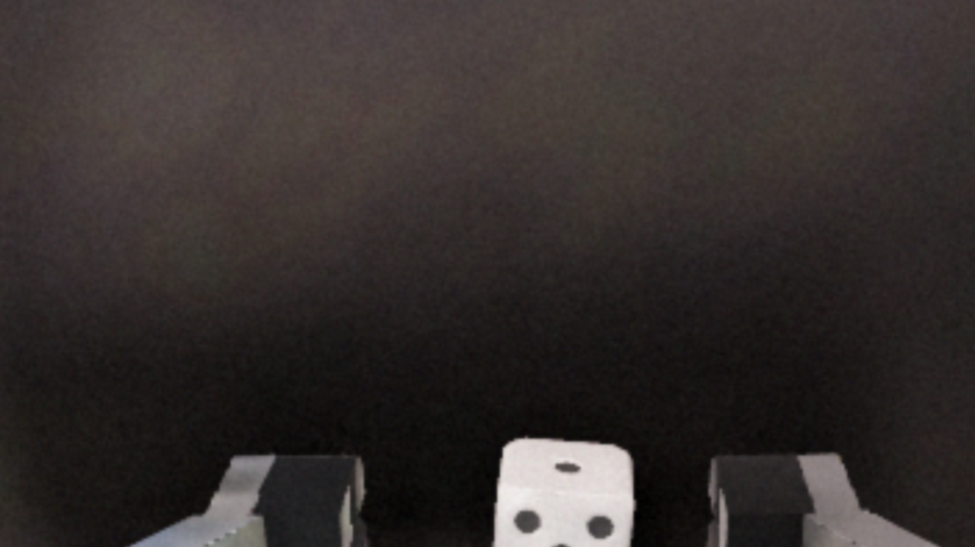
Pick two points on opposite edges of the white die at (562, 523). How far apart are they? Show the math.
Physical span ~ 1.6 cm
Opposite edges: (495, 518), (630, 528)
Span in pixels = sqrt((630 - 495)**2 + (528 - 518)**2) = 135 px
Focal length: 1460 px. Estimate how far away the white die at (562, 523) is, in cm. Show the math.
Depth = focal length * physical span / span in pixels = 1460 * 1.6 / 135 = 17.3 cm
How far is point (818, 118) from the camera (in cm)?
16.6
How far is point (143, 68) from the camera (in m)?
0.166
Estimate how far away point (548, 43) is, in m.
0.164
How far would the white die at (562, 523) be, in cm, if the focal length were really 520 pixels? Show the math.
Depth = focal length * physical span / span in pixels = 520 * 1.6 / 135 = 6.2 cm
